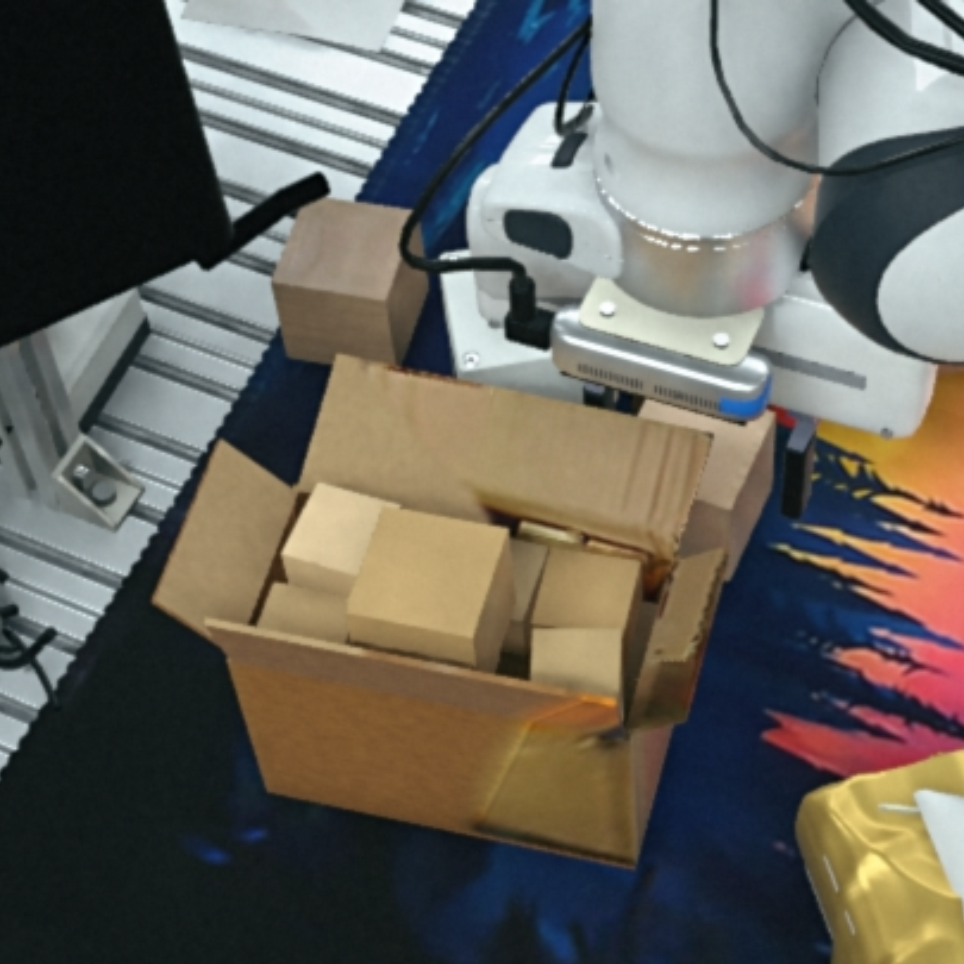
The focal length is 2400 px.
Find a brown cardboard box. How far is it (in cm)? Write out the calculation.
Location: (412, 760)
Opposite edges: (174, 545), (702, 657)
Span in pixels = √((702 - 174)² + (657 - 545)²) = 540 px
Real span ≈ 21.9 cm
Depth = focal length × real span / span in pixels = 2400 × 21.9 / 540 = 97.3 cm
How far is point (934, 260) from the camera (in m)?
0.795
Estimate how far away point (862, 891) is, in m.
0.969
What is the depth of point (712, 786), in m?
1.054
